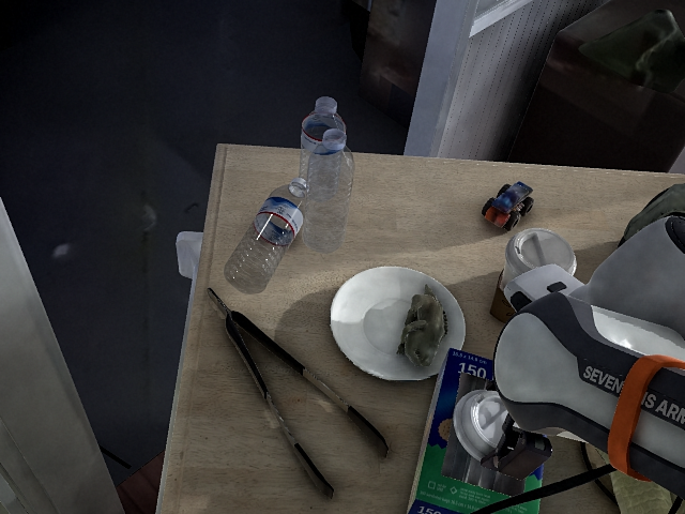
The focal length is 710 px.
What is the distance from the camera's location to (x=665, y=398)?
0.37 metres

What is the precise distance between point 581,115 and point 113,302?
1.36m

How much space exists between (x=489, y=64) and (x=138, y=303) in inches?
45.76

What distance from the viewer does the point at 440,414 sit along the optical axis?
0.79 metres

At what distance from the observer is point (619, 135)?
1.70m

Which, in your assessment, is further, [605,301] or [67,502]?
[67,502]

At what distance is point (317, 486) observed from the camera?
0.80m

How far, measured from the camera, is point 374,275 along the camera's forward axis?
0.99 m

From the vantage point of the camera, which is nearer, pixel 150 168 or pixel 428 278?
pixel 428 278

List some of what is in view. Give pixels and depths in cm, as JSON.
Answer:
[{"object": "standing water bottle", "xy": [328, 236], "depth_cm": 99.2}, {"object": "clear plastic bottle", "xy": [256, 241], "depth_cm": 94.9}]

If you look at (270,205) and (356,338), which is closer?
(356,338)

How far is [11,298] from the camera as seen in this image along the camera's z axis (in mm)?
930

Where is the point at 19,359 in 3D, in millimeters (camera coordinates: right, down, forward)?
(-464, 147, 1020)

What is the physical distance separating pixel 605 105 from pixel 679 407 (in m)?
1.47

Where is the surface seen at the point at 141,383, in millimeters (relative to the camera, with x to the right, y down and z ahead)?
(-531, 336, 1877)

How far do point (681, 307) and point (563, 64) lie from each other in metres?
1.34

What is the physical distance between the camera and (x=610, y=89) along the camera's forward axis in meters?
1.66

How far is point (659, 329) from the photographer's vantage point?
49.7cm
